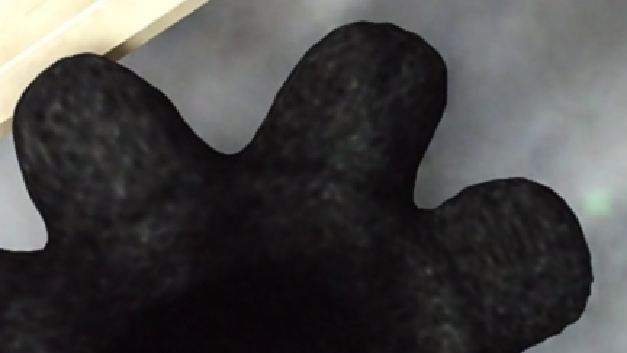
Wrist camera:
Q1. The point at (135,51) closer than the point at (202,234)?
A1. No.

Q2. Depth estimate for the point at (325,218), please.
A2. Approx. 15.3 centimeters.

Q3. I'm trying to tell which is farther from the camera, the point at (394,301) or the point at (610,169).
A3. The point at (610,169).

